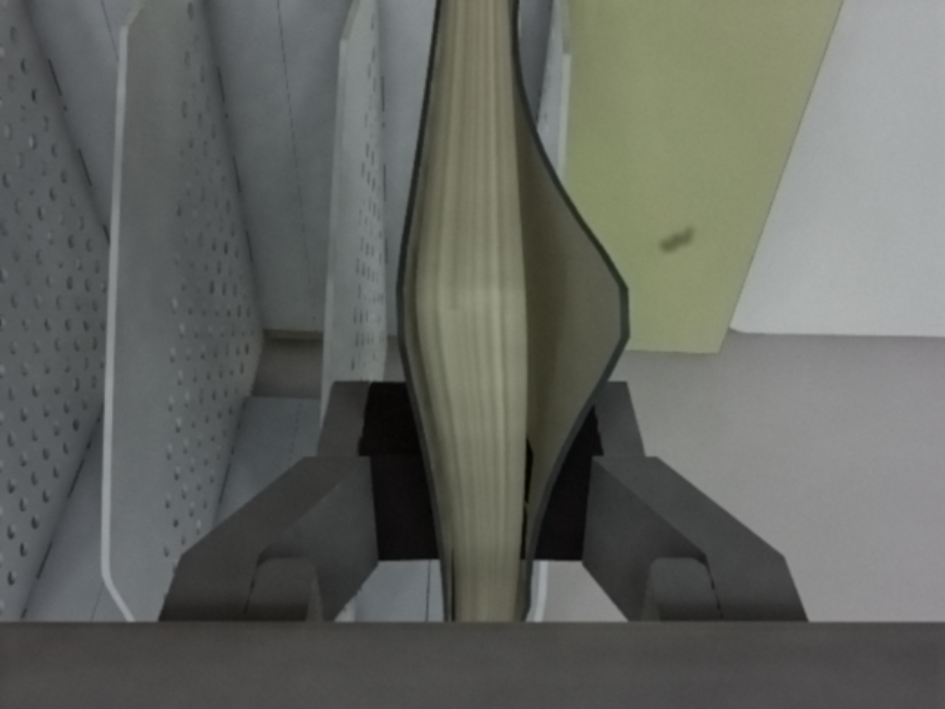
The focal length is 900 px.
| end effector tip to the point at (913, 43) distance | 430 millimetres |
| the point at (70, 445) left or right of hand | Left |
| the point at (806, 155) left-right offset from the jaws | Right by 186 millimetres |
